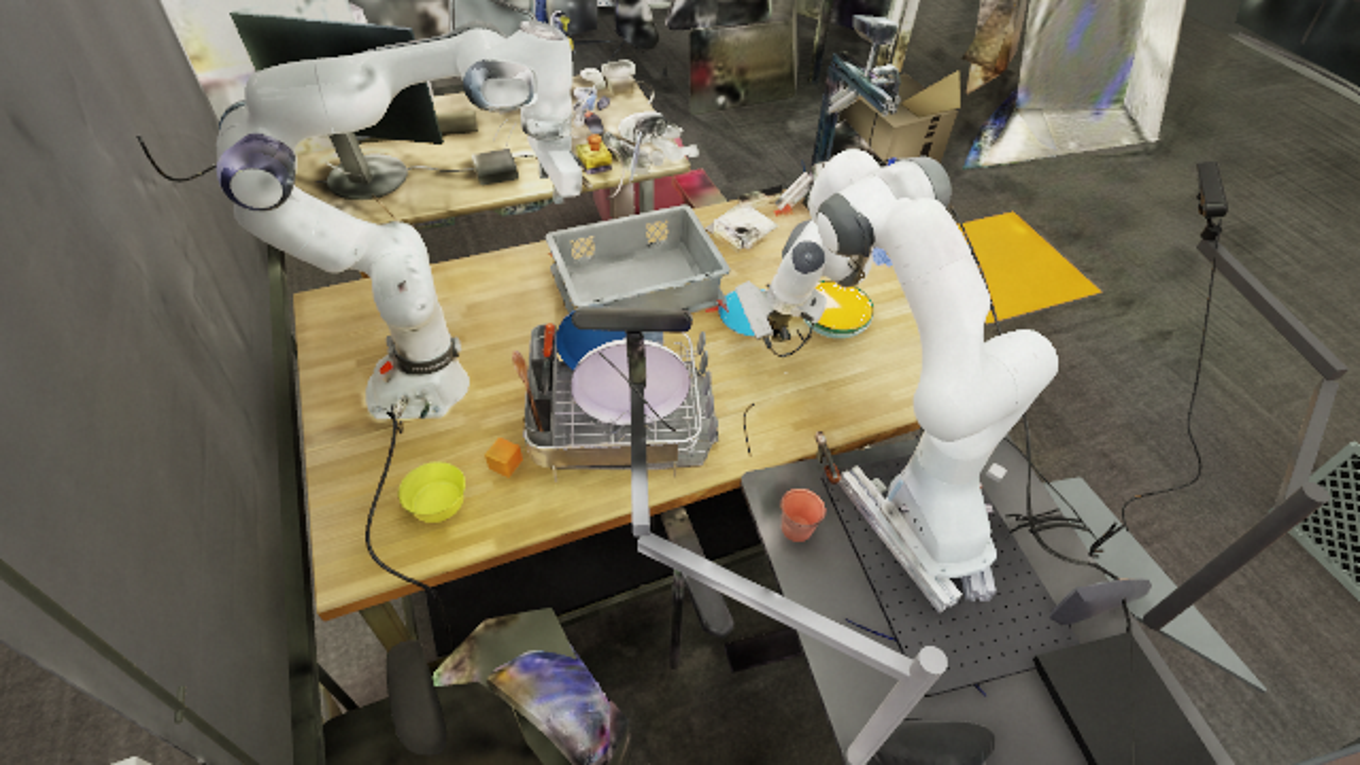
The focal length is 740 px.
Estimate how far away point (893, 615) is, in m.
1.292
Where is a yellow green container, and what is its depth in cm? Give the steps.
Position in the image: (434, 487)
Endpoints: (412, 512), (456, 468)
Size in the image = √((456 − 412)² + (512 − 468)²) = 62 px
Real size ≈ 12.2 cm
Distance = focal length × real size / size in the image = 740 × 12.2 / 62 = 145.6 cm
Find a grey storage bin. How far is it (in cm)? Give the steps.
Position in the image: (634, 260)
Endpoints: (556, 285), (720, 252)
Size in the image = √((720 − 556)² + (285 − 252)²) = 167 px
Real size ≈ 42.9 cm
Distance = focal length × real size / size in the image = 740 × 42.9 / 167 = 190.1 cm
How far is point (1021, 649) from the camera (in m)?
1.258
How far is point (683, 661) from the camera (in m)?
2.008
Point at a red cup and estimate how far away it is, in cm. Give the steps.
Position in the image: (806, 517)
Endpoints: (802, 488), (802, 541)
Size in the image = 541 − 488 = 53 px
Real size ≈ 9.8 cm
Distance = focal length × real size / size in the image = 740 × 9.8 / 53 = 136.8 cm
